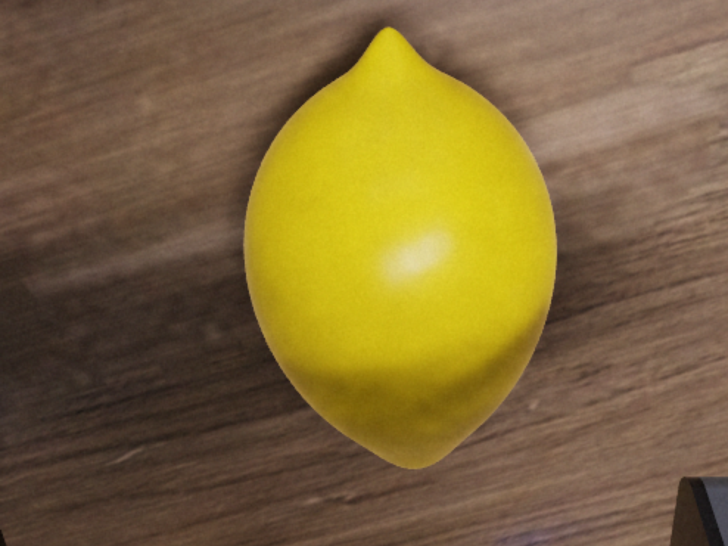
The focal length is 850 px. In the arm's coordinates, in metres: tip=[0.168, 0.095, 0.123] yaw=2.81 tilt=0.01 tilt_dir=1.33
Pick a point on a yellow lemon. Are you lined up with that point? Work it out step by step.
Yellow lemon: pixel (338, 225)
Going straight down, the gripper lands at: (367, 349)
Error right in the image ≈ -0.004 m
Error up in the image ≈ 0.020 m
Image right, in the arm's axes = (cos(yaw), sin(yaw)) = (cos(2.81), sin(2.81)) = (-0.946, 0.326)
Image up, in the arm's axes = (-sin(yaw), cos(yaw)) = (-0.326, -0.946)
Move = error right * image right + error up * image up = -0.004 * (-0.946, 0.326) + 0.020 * (-0.326, -0.946) = (-0.003, -0.020) m
New position = tip + move = (0.168, 0.095) + (-0.003, -0.020) = (0.165, 0.075) m
Length of the move = sqrt((-0.003)^2 + (-0.020)^2) = 0.02022 m
Lined up (within 0.02 m)? 0.02022 >= 0.02, so no
